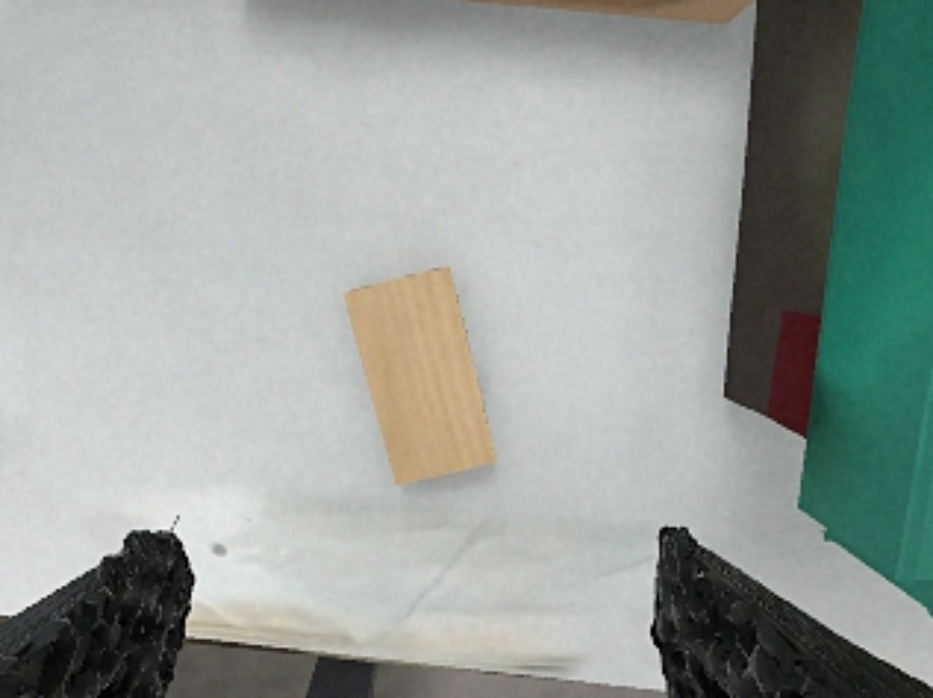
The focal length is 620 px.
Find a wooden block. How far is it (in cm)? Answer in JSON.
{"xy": [451, 422], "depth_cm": 29.7}
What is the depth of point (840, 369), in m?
0.17
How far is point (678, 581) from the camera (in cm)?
9.1
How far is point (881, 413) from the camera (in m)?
0.15
